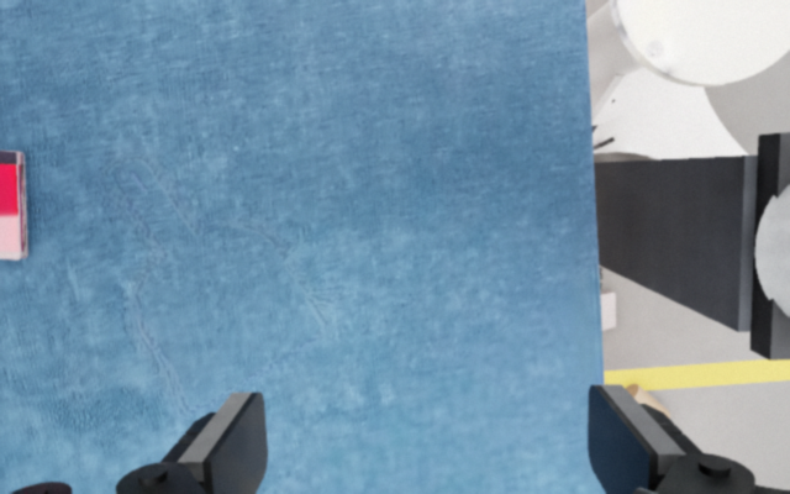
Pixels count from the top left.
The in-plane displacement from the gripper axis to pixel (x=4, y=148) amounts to 32.4 centimeters left and 7.6 centimeters up.
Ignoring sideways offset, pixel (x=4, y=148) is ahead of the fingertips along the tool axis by 30.2 centimeters.
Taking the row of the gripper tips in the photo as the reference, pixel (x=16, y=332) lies above it.
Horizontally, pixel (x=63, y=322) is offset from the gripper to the left.
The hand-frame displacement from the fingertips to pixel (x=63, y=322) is 28.8 centimeters left, 6.4 centimeters down and 30.0 centimeters forward.
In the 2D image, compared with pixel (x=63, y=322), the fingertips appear lower.
